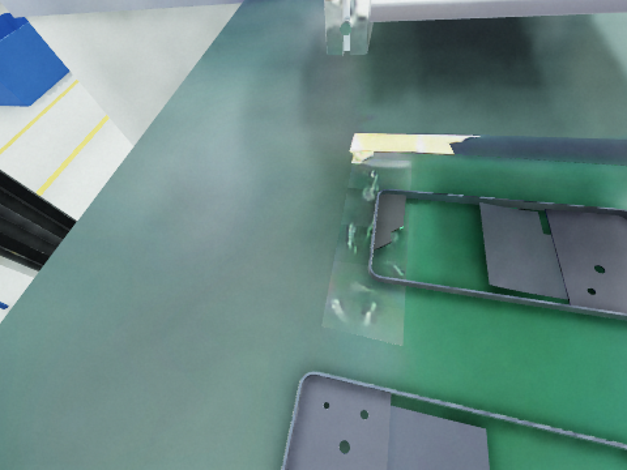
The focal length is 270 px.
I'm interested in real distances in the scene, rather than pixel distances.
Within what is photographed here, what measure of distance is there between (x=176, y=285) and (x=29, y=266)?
41.3 cm

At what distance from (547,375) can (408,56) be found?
13.25 inches

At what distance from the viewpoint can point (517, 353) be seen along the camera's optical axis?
6.09 inches

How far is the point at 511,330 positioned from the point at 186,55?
30.22 inches

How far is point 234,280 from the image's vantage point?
7.68 inches

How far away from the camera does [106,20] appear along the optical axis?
1.902ft

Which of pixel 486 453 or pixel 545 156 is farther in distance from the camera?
pixel 545 156

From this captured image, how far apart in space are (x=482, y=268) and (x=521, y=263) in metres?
0.023

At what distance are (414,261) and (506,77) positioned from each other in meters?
0.242

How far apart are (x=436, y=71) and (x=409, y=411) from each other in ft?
1.078

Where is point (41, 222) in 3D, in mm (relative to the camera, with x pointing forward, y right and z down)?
(425, -438, -19)

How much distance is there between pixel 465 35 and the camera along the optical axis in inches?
13.16

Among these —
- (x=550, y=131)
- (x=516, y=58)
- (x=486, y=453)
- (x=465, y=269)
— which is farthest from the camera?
(x=516, y=58)

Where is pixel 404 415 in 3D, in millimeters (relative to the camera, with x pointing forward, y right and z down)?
(143, 47, 95)

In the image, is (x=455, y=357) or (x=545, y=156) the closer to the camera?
(x=455, y=357)

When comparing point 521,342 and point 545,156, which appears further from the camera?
point 545,156

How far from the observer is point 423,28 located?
355 mm

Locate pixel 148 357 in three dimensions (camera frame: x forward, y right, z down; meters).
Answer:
(0.173, -0.107, 0.079)

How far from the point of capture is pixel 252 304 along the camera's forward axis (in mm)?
184

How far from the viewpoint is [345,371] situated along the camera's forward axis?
0.158 meters

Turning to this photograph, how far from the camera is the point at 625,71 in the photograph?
10.63 inches

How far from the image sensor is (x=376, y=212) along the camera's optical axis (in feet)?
0.669

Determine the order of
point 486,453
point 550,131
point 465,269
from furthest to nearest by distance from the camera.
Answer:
point 550,131 > point 465,269 > point 486,453
